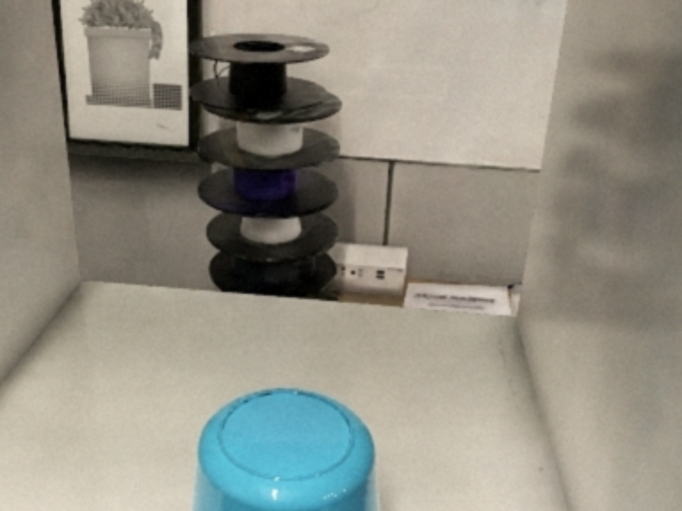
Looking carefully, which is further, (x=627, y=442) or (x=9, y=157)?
(x=9, y=157)

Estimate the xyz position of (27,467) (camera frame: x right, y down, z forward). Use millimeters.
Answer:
(-145, 98, 348)

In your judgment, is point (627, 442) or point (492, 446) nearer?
point (627, 442)

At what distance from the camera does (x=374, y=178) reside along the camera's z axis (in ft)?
4.349

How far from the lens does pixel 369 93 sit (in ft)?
4.130

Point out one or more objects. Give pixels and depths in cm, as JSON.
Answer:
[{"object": "filament spool", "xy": [248, 82], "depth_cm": 104.7}]

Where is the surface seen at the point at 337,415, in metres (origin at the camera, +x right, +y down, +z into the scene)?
(-0.002, 0.053, 0.261)

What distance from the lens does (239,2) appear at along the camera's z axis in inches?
47.80

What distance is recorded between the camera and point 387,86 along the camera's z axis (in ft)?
4.103

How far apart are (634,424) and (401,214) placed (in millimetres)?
1088

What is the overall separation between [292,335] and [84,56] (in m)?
0.972

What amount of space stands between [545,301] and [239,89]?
736 millimetres

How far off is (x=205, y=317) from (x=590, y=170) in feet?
0.797

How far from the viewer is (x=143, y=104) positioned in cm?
127.6

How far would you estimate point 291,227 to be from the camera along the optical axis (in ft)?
3.697

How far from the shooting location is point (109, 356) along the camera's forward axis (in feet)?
1.410

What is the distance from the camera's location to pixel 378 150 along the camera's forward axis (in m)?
1.301

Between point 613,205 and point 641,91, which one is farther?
point 613,205
